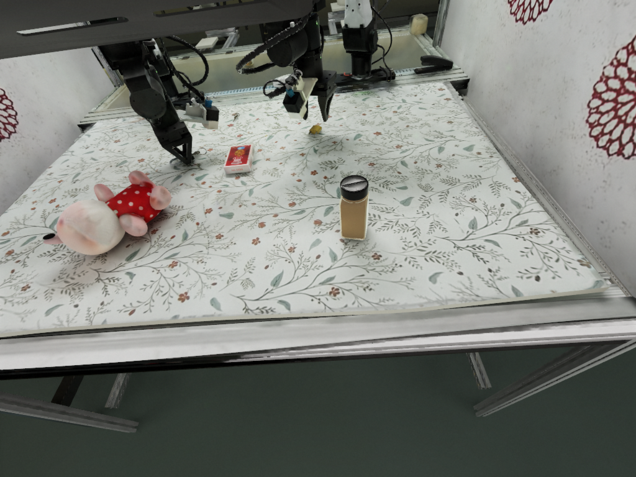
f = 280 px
Say how far the black stapler at (x=428, y=60) is from the red card box at (x=240, y=154). Approximately 654 mm.
Say how far the pink plush toy at (x=104, y=215) is from the brown jar at (x=352, y=226). Approximately 430 mm.
Say how far the surface at (x=163, y=68) is from the surface at (x=590, y=215). Approximately 1060 mm.
Say how far the surface at (x=183, y=287) is from the surface at (x=12, y=246). Approximately 412 mm.
